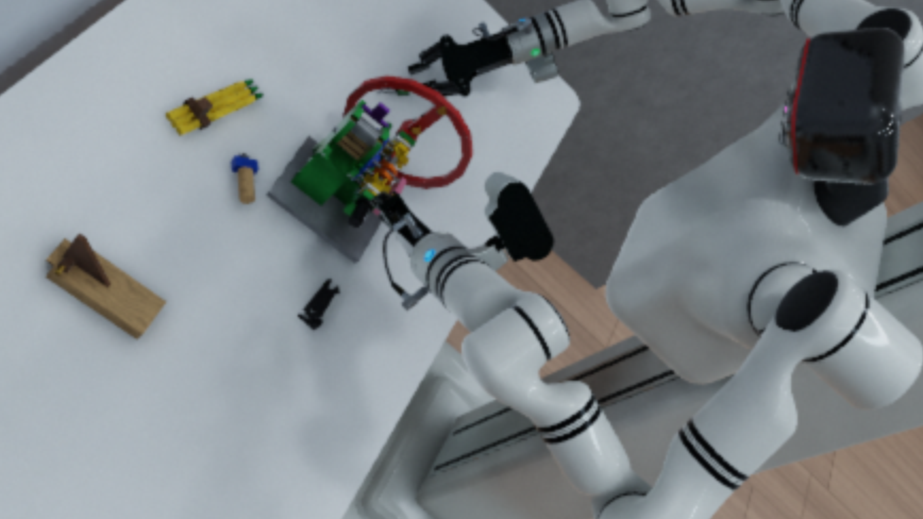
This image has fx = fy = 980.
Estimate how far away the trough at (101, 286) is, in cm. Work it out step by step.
Real span ≈ 12.3 cm
Edge pixels: (55, 249), (150, 325)
Apparent span = sqrt((150 - 55)^2 + (325 - 249)^2) = 122 px
Distance from the camera = focal length * real span / apparent span = 980 * 12.3 / 122 = 98.8 cm
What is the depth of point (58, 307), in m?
1.02
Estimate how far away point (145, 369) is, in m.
1.05
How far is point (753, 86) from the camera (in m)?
2.04
